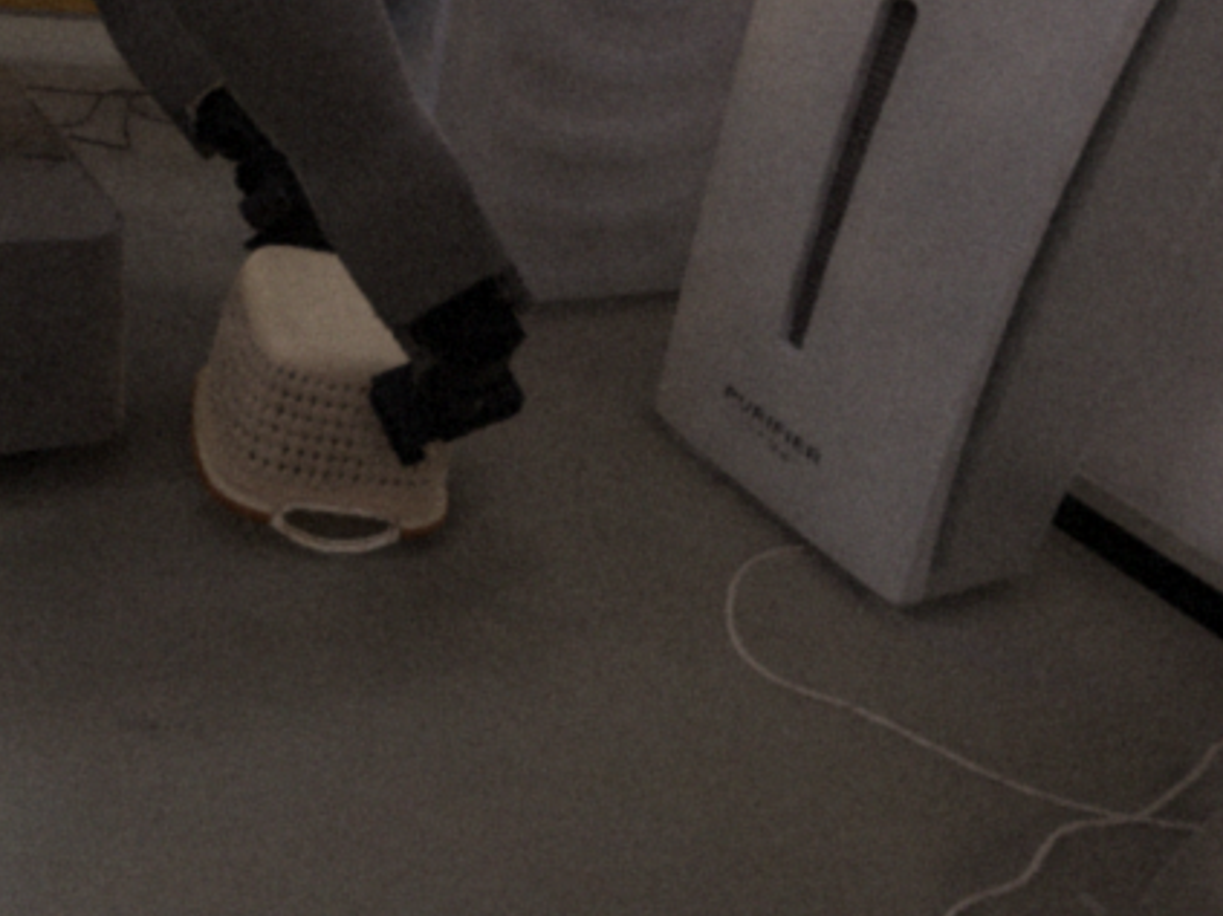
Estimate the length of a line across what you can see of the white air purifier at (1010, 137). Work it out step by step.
Physical size ≈ 40.6 cm
Edges: (752, 16), (1190, 222)
Size in pixels = √((1190 − 752)² + (222 − 16)²) = 484 px
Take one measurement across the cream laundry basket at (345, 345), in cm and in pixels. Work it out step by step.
Physical size ≈ 26.7 cm
Edges: (231, 290), (378, 548)
Size in pixels = √((378 − 231)² + (548 − 290)²) = 297 px
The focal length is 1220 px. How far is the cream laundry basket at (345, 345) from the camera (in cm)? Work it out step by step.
Distance = focal length × physical size / size in pixels = 1220 × 26.7 / 297 = 109.7 cm
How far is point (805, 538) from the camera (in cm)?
120.4
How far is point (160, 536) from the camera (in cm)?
103.7
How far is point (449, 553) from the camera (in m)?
1.084
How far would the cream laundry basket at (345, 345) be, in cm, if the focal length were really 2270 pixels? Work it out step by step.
Distance = focal length × physical size / size in pixels = 2270 × 26.7 / 297 = 204.1 cm
